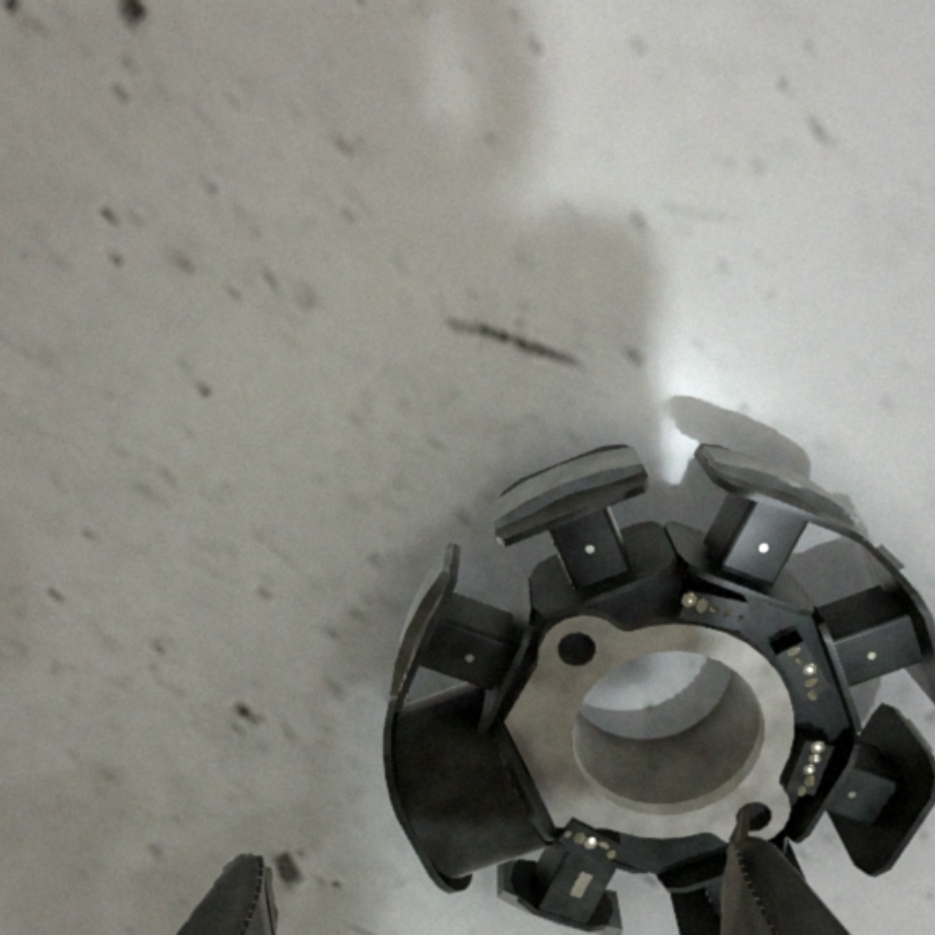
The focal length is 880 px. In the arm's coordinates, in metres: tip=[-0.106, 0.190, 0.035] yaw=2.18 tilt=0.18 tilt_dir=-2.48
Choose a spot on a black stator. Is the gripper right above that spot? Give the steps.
Black stator: pixel (517, 763)
Spot straight below the gripper: (500, 700)
Offset right in the picture: about 0.003 m
Offset up in the picture: about -0.013 m
Picture right, in the arm's axes = (cos(yaw), sin(yaw)) = (cos(2.18), sin(2.18)) = (-0.572, 0.820)
Picture up, in the arm's axes = (-sin(yaw), cos(yaw)) = (-0.820, -0.572)
Move = offset right * picture right + offset up * picture up = 0.003 * (-0.572, 0.820) + (-0.013) * (-0.820, -0.572) = (0.009, 0.010) m
Goal = tip + move = (-0.106, 0.190) + (0.009, 0.010) = (-0.097, 0.200) m
Distance to move = sqrt(0.009^2 + 0.010^2) = 0.013 m
Lined up (within 0.02 m)? 0.013 < 0.02, so yes
